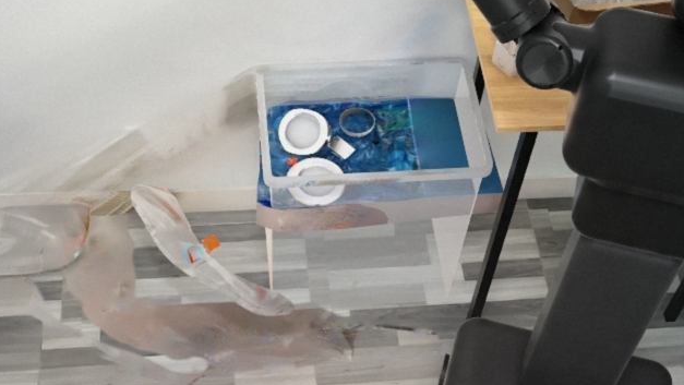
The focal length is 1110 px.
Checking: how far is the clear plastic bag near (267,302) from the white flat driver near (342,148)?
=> 1.2 ft
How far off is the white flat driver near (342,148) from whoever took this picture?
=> 8.1 ft
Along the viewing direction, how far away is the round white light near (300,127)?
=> 8.2 ft
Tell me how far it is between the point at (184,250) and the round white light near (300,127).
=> 1.2 ft
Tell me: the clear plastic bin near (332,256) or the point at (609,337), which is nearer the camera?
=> The point at (609,337)
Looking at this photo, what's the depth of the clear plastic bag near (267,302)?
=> 7.9 ft
